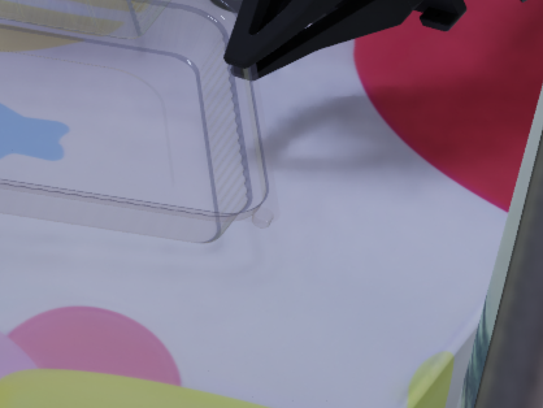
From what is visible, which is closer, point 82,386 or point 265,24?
point 82,386

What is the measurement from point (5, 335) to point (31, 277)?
0.052 m

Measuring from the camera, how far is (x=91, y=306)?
1458 millimetres

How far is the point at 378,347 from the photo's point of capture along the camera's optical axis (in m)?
1.472

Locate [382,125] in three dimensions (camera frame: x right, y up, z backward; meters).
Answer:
(0.051, 0.036, -1.660)

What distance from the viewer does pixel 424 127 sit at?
5.465 ft

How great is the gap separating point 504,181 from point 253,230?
145 millimetres

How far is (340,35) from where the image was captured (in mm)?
1592

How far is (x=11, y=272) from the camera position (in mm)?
1470

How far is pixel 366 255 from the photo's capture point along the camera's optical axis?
1542 millimetres

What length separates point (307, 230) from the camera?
1552mm

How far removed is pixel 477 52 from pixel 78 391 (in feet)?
1.391

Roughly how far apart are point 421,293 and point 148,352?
144mm

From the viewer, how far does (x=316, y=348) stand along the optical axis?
1461 mm

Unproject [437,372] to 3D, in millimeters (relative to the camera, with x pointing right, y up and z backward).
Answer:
(67, -68, -1468)

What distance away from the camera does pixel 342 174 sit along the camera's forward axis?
160.7 centimetres

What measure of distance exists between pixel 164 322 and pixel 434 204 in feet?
0.618

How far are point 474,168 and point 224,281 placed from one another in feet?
0.610

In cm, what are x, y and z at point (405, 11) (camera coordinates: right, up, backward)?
(6.0, 8.6, -160.1)
